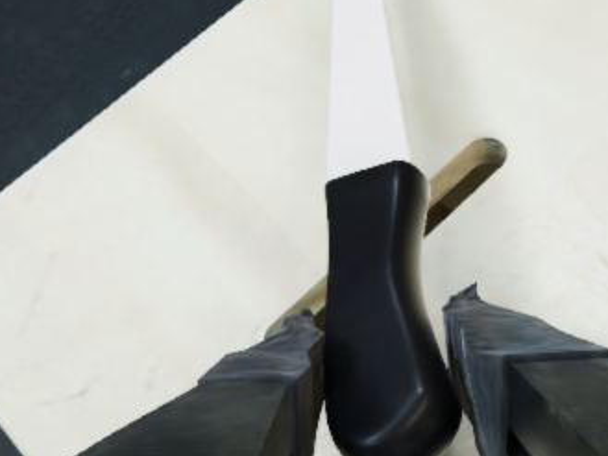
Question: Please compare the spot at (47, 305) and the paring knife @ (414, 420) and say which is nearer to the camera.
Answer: the paring knife @ (414, 420)

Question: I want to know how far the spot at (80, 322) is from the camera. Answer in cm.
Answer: 19.4 centimetres

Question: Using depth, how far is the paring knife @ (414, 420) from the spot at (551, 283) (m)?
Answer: 0.056 metres

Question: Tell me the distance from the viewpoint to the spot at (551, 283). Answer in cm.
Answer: 17.6 centimetres

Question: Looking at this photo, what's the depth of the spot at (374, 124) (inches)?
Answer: 6.8 inches

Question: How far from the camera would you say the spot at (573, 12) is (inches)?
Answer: 8.2 inches

